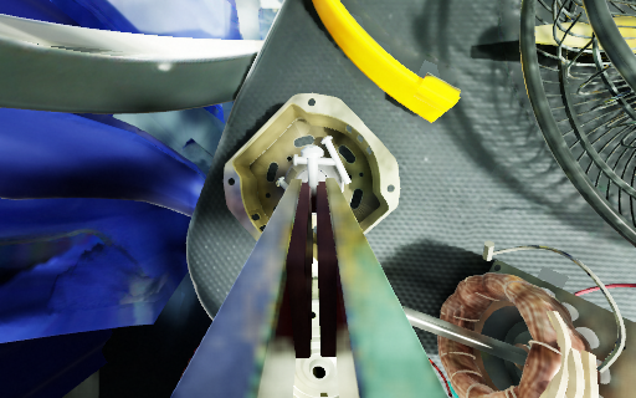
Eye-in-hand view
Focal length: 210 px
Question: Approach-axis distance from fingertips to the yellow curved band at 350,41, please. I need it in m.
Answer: 0.096 metres

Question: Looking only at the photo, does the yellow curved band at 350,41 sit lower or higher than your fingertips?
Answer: higher

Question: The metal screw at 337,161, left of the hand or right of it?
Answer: right

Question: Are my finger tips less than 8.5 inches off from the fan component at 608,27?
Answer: yes

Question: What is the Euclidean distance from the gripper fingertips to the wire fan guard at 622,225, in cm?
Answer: 14.6 centimetres

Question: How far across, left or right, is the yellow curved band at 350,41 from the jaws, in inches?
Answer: 0.9 inches right

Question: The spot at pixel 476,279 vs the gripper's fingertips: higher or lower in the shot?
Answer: lower

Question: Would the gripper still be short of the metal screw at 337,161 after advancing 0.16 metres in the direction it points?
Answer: no

